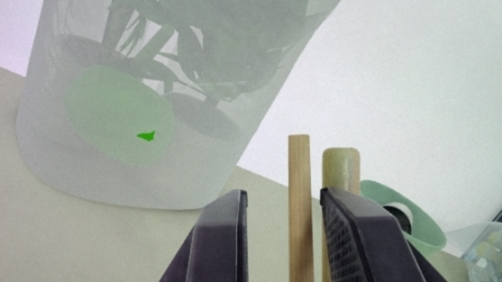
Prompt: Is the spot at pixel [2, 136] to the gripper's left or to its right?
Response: Left.

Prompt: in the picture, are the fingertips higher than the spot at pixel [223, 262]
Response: Yes.

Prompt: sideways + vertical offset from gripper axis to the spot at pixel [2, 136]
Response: Left by 22.5 centimeters, down by 12.0 centimeters.

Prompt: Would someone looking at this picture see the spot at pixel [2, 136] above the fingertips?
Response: Yes.

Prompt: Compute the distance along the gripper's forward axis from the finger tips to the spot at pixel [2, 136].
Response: Roughly 30.2 centimeters.

